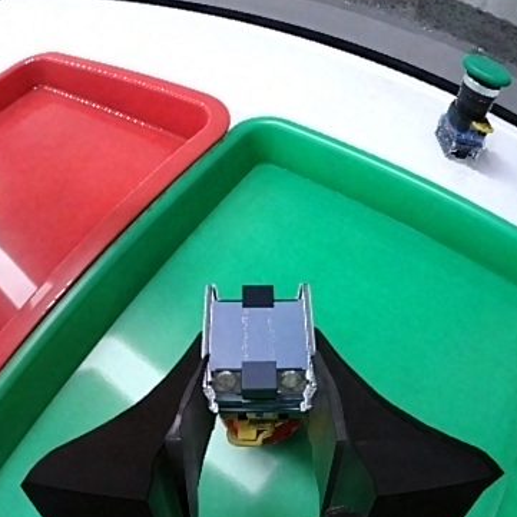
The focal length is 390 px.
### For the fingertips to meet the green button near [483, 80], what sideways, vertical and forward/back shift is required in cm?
I'd say 15.0 cm to the right, 10.0 cm up and 13.6 cm forward.

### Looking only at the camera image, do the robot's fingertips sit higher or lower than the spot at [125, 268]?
The robot's fingertips are lower in the camera image.

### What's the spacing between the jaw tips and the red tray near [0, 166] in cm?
Approximately 26.0 cm.

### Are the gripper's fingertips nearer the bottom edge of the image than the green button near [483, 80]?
Yes.

